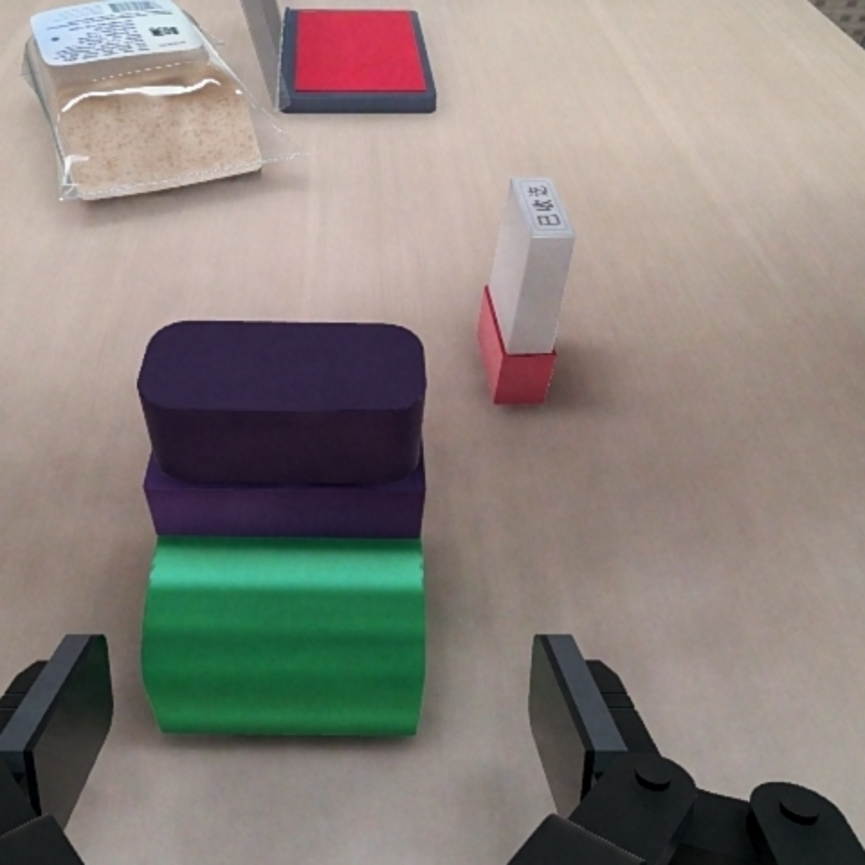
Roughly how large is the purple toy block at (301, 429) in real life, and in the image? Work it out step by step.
Physical size ≈ 5.7 cm
Opposite edges: (147, 429), (421, 429)
Size in pixels = 421 − 147 = 274 px
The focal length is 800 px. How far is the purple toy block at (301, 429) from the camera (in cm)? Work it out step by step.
Depth = focal length × physical size / size in pixels = 800 × 5.7 / 274 = 16.6 cm
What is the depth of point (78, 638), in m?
0.155
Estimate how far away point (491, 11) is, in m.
0.528
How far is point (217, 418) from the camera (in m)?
0.161
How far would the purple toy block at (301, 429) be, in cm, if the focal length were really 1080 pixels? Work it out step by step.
Depth = focal length × physical size / size in pixels = 1080 × 5.7 / 274 = 22.5 cm
